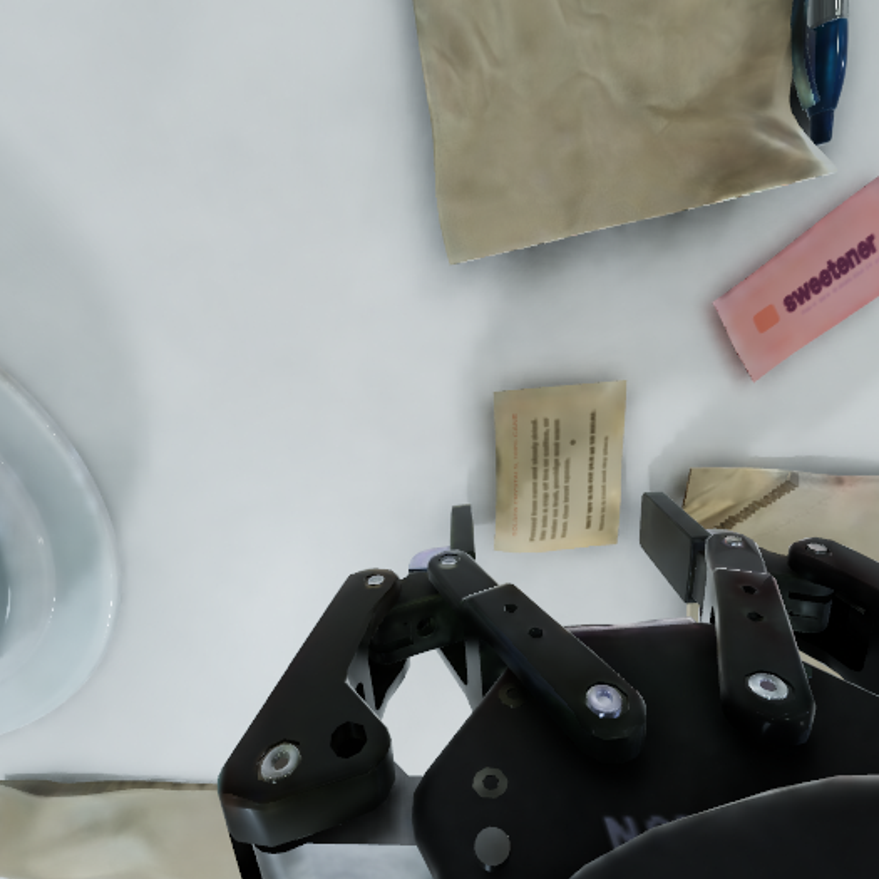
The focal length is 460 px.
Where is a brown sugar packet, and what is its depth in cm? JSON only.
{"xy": [539, 436], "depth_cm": 15.8}
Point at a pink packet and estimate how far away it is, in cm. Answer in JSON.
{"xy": [878, 255], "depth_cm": 14.9}
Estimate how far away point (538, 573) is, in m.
0.18
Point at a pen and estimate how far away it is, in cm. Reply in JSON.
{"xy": [812, 86], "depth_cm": 13.0}
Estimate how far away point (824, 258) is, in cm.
14.8
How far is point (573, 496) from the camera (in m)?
0.17
